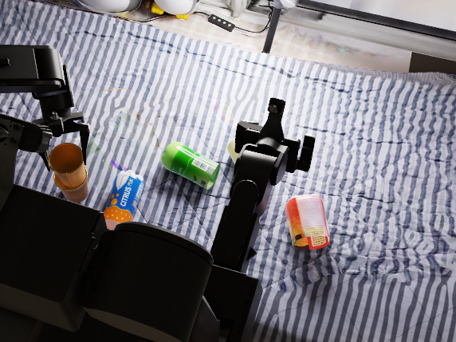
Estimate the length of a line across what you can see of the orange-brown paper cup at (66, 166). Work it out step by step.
True size ≈ 9.6 cm
Edge pixels: (63, 142), (70, 186)
Apparent size = √((70 − 63)² + (186 − 142)²) = 45 px
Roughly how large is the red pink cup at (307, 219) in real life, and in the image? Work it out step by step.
True size ≈ 12.2 cm
Edge pixels: (302, 195), (313, 249)
Apparent size = √((313 − 302)² + (249 − 195)²) = 55 px
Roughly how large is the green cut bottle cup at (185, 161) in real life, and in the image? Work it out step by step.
True size ≈ 13.2 cm
Edge pixels: (165, 151), (216, 177)
Apparent size = √((216 − 165)² + (177 − 151)²) = 57 px
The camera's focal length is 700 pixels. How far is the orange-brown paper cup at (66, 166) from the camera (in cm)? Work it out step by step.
Distance from the camera = focal length × true size / apparent size = 700 × 9.6 / 45 = 149.3 cm
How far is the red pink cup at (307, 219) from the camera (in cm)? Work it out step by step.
Distance from the camera = focal length × true size / apparent size = 700 × 12.2 / 55 = 155.3 cm
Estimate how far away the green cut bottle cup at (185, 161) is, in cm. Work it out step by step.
Distance from the camera = focal length × true size / apparent size = 700 × 13.2 / 57 = 162.1 cm
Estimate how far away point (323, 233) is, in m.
1.42
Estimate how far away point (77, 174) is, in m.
1.42
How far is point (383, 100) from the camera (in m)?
1.64
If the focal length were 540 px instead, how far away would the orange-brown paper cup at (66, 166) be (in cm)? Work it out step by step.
Distance from the camera = focal length × true size / apparent size = 540 × 9.6 / 45 = 115.2 cm
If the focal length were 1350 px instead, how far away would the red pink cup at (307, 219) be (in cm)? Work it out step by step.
Distance from the camera = focal length × true size / apparent size = 1350 × 12.2 / 55 = 299.5 cm
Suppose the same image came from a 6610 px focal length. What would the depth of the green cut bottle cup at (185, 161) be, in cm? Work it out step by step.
Distance from the camera = focal length × true size / apparent size = 6610 × 13.2 / 57 = 1530.7 cm
